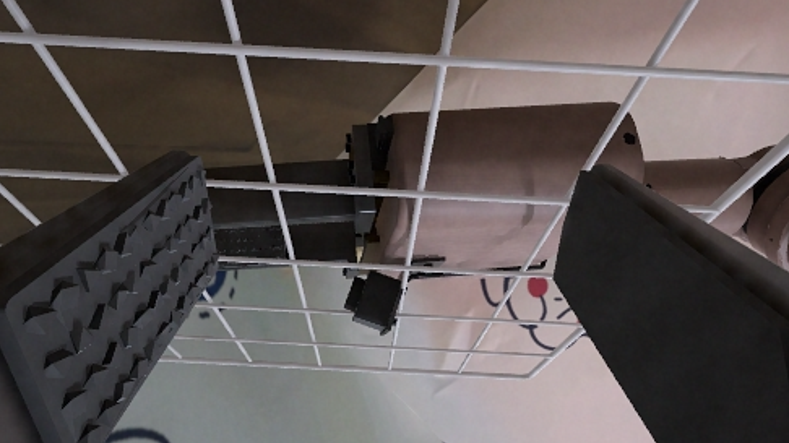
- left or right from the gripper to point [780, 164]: right
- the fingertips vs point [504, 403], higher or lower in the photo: higher
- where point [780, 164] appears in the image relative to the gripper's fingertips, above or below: above
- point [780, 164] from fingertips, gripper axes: right: 21 cm, down: 4 cm, forward: 16 cm
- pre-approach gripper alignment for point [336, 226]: left: 3 cm, down: 7 cm
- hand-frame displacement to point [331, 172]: left: 2 cm, down: 2 cm, forward: 10 cm
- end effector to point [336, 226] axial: 16 cm
